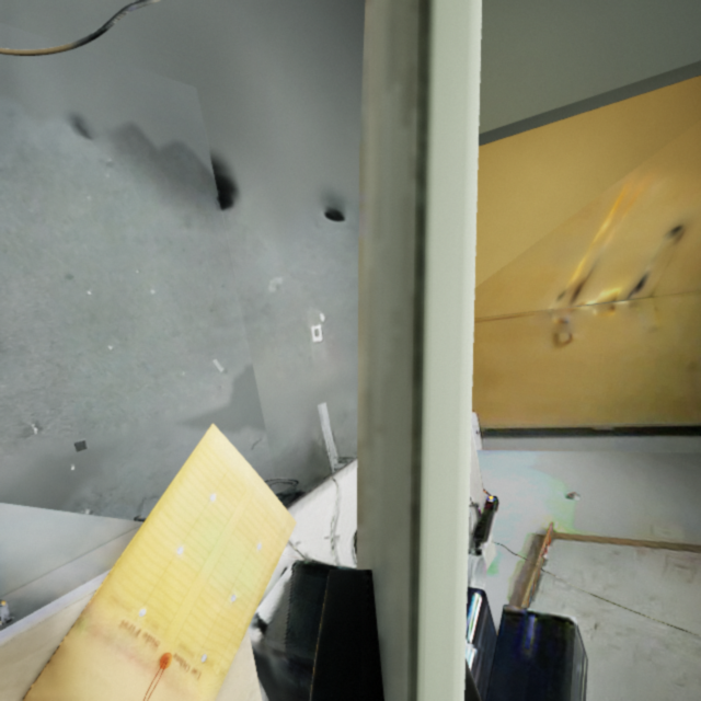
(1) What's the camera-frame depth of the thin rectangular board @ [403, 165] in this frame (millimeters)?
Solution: About 30 mm
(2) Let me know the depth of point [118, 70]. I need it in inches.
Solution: About 64.5 in
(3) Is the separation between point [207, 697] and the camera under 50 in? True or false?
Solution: True
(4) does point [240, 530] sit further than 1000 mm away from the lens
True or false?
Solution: False
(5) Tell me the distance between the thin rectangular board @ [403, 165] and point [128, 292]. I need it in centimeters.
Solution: About 172.3 cm
